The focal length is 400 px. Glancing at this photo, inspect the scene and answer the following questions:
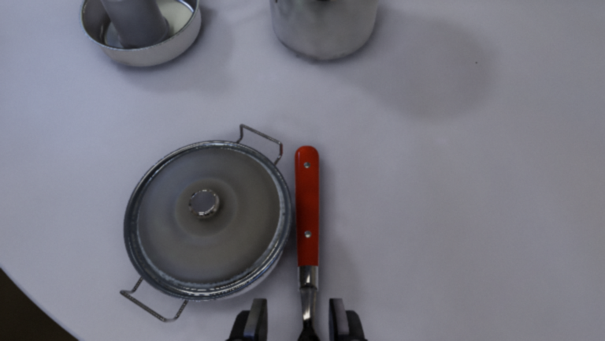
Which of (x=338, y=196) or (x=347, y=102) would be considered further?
(x=347, y=102)

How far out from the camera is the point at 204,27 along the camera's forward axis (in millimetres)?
354

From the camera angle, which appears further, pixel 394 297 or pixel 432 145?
pixel 432 145

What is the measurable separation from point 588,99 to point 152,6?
35.4 centimetres

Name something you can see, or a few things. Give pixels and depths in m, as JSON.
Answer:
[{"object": "fork", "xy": [307, 264], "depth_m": 0.249}, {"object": "small silver pot", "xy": [228, 294], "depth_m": 0.216}]

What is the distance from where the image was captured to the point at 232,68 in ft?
1.095

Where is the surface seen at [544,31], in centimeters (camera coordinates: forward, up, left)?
(34.6, 12.1, -21.1)

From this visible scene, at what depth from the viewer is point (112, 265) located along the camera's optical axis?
0.263 metres

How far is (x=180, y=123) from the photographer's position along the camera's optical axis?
31.1cm

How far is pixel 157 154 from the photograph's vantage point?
11.77 inches

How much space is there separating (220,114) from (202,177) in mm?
92

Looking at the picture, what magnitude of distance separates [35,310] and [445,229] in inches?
41.38

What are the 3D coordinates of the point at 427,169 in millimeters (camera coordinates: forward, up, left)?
(290, 1, -91)

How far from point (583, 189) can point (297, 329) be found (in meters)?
0.222

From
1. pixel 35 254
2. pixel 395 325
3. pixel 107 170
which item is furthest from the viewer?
pixel 107 170

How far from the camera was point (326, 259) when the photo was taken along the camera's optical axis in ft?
0.861

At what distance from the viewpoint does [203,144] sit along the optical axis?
25.8 centimetres

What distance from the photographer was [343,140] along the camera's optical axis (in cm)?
30.2
